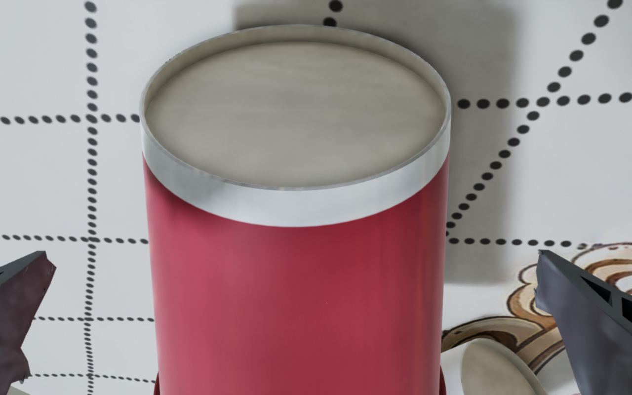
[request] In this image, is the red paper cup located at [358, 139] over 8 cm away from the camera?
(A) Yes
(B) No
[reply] A
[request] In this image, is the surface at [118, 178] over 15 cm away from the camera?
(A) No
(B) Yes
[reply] B
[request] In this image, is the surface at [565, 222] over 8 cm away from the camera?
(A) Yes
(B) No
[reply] A
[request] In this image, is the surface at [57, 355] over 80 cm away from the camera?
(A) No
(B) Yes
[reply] A
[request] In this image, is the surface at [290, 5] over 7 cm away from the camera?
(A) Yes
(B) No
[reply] A
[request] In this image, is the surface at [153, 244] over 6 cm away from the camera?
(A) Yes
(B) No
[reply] A
